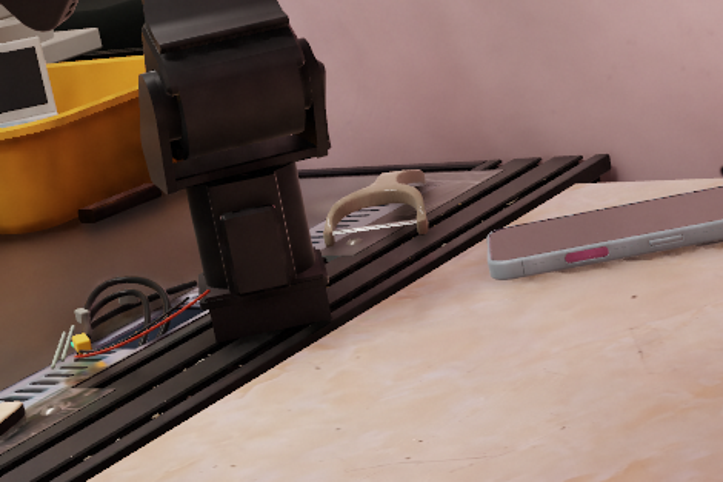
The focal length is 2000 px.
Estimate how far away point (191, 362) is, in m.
0.990
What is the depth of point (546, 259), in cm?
101.8
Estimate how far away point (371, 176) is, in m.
1.327
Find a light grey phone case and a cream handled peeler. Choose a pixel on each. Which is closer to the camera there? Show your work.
Light grey phone case: pixel (619, 250), depth ≈ 101.7 cm
Cream handled peeler: pixel (388, 193), depth ≈ 117.3 cm
Comparison: 101.7 < 117.3
Closer to the camera: light grey phone case
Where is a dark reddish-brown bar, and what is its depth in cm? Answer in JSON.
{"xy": [116, 202], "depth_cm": 134.8}
